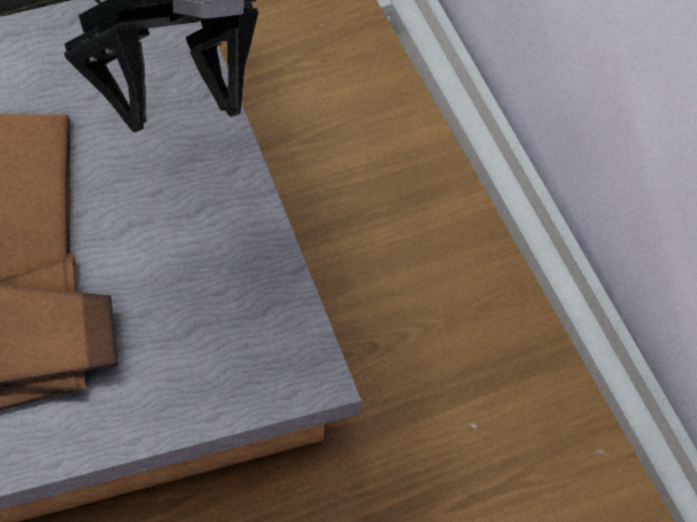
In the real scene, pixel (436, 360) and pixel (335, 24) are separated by 1.1 ft, point to point.
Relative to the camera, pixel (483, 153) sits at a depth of 9.5 ft.
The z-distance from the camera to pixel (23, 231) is 8.7 ft.
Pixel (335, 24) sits 9.5 ft from the camera.
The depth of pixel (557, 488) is 8.7 ft.
